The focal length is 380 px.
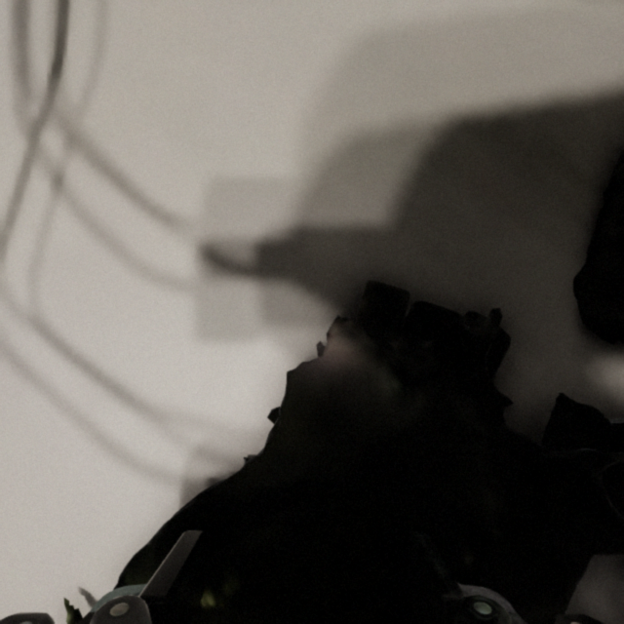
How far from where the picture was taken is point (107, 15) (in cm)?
18.1

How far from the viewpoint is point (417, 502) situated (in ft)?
0.452

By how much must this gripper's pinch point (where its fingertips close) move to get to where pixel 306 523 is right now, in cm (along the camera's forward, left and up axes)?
(-0.6, -0.1, 1.2)

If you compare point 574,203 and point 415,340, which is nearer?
point 415,340

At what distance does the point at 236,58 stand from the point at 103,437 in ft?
0.597

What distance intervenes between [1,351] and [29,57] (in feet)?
0.450

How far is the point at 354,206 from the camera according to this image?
174mm

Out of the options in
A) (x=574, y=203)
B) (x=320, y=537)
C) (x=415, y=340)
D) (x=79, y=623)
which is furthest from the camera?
(x=574, y=203)

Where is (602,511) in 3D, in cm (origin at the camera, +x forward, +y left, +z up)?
(13.5, -10.3, -7.0)

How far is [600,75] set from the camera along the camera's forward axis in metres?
0.181

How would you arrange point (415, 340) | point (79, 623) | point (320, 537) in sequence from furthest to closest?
point (415, 340) → point (320, 537) → point (79, 623)

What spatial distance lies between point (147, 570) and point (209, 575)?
0.028 metres

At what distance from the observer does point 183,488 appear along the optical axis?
16.3 centimetres

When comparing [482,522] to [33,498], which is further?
[33,498]

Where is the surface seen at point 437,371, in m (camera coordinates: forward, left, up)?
(0.147, -0.048, -0.023)

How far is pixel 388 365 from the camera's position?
14.8cm

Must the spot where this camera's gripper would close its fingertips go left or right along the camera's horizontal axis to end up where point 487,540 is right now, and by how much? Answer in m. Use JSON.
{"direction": "right", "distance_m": 0.063}

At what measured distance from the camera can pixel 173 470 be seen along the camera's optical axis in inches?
6.44

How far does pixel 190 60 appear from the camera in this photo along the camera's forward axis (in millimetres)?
180

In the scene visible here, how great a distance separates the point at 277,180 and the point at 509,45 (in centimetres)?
12.8

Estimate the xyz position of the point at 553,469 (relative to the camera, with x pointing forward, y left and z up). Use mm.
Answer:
(137, -87, -56)

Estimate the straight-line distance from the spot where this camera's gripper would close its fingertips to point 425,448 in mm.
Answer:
57

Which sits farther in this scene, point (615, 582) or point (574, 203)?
point (574, 203)

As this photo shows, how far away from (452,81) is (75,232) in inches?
7.36

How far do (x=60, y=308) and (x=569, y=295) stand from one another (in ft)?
0.742

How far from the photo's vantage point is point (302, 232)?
173 millimetres

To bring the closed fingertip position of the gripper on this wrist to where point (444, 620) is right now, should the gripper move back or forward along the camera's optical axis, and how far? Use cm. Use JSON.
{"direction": "back", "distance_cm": 4.5}
